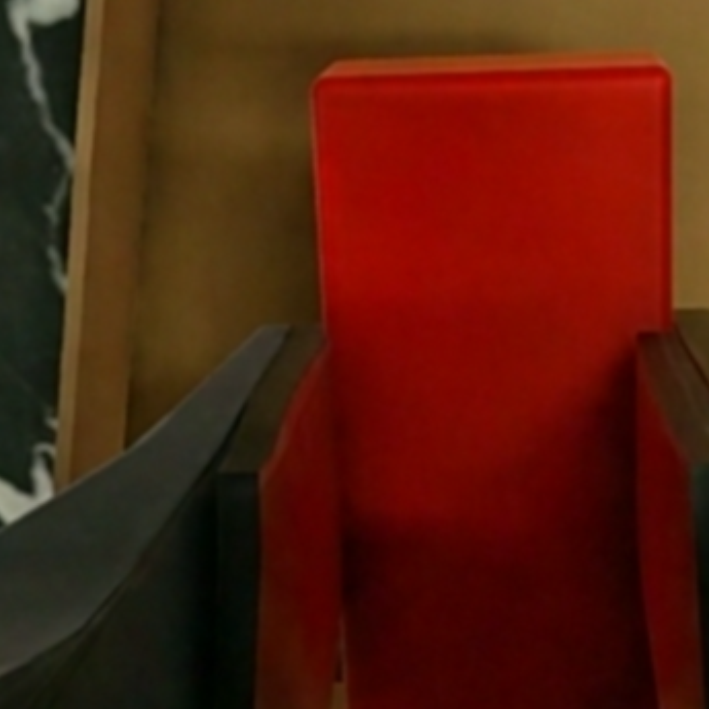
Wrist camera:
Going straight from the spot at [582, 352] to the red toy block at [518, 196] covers 14 mm.
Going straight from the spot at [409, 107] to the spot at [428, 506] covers 34 mm.
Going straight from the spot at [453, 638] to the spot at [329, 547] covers 16 mm.
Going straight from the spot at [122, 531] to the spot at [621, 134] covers 57 mm.
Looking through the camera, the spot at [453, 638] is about 148 mm away.
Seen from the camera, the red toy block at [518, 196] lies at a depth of 137 mm.
